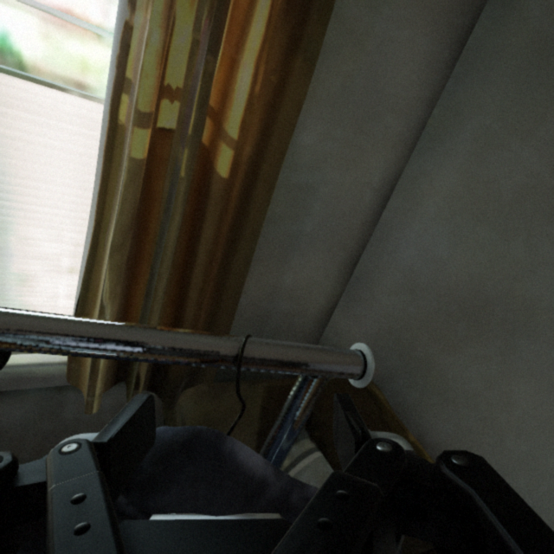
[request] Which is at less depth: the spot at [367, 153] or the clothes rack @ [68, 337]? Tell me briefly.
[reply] I'd say the clothes rack @ [68, 337].
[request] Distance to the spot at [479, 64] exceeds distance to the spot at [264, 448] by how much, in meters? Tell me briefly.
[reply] Roughly 1.07 m.
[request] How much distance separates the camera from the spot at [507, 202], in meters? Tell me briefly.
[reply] Somewhere near 1.26 m.
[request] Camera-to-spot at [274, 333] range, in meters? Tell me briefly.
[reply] Depth: 1.81 m.
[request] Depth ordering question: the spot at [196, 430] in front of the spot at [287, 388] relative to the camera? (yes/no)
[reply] yes
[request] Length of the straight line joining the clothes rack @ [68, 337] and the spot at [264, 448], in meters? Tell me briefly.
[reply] Roughly 0.21 m.
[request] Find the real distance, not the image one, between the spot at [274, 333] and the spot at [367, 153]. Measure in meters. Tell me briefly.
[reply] Close to 0.99 m.
